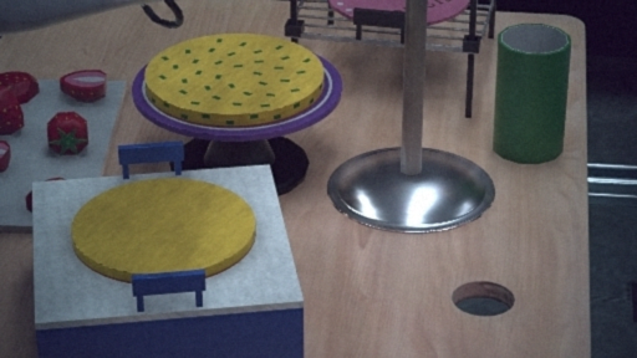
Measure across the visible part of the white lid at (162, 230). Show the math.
True size ≈ 19.1 cm
Edge pixels: (33, 241), (283, 220)
Apparent size = √((283 − 33)² + (241 − 220)²) = 251 px
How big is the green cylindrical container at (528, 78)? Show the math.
True size ≈ 12.7 cm
Edge pixels: (527, 163), (535, 23)
Apparent size = √((535 − 527)² + (163 − 23)²) = 140 px
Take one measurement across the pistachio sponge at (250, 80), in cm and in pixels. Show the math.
True size ≈ 15.4 cm
Edge pixels: (145, 80), (324, 80)
Apparent size = 324 − 145 = 179 px
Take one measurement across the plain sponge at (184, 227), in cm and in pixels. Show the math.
True size ≈ 13.9 cm
Edge pixels: (71, 235), (254, 223)
Apparent size = √((254 − 71)² + (235 − 223)²) = 183 px
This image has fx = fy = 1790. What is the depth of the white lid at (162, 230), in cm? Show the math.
Distance from the camera = focal length × true size / apparent size = 1790 × 19.1 / 251 = 136.2 cm
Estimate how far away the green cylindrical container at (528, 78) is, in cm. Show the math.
Distance from the camera = focal length × true size / apparent size = 1790 × 12.7 / 140 = 162.4 cm
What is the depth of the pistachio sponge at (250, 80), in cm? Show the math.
Distance from the camera = focal length × true size / apparent size = 1790 × 15.4 / 179 = 154.0 cm
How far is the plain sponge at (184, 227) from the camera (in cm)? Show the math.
Distance from the camera = focal length × true size / apparent size = 1790 × 13.9 / 183 = 136.0 cm
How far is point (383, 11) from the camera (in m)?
1.64
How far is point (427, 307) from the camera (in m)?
1.41
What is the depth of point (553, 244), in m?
1.50
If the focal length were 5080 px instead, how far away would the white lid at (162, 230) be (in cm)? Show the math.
Distance from the camera = focal length × true size / apparent size = 5080 × 19.1 / 251 = 386.6 cm
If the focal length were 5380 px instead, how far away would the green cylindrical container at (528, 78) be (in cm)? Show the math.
Distance from the camera = focal length × true size / apparent size = 5380 × 12.7 / 140 = 488.0 cm
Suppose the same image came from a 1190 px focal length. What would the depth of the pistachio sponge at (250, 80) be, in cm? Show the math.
Distance from the camera = focal length × true size / apparent size = 1190 × 15.4 / 179 = 102.4 cm
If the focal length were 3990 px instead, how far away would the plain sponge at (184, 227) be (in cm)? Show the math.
Distance from the camera = focal length × true size / apparent size = 3990 × 13.9 / 183 = 303.1 cm
